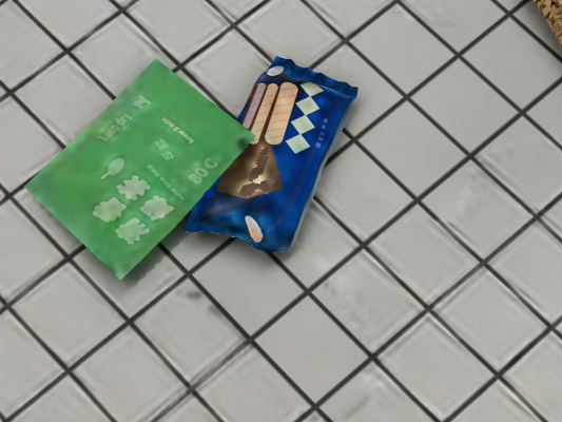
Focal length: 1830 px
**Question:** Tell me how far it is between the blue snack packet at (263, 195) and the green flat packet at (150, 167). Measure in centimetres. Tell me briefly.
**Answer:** 5.9 centimeters or so.

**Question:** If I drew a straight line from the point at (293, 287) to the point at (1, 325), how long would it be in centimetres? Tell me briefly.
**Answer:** approx 14.3 centimeters

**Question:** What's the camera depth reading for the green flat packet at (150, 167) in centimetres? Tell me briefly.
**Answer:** Depth: 90.6 centimeters.

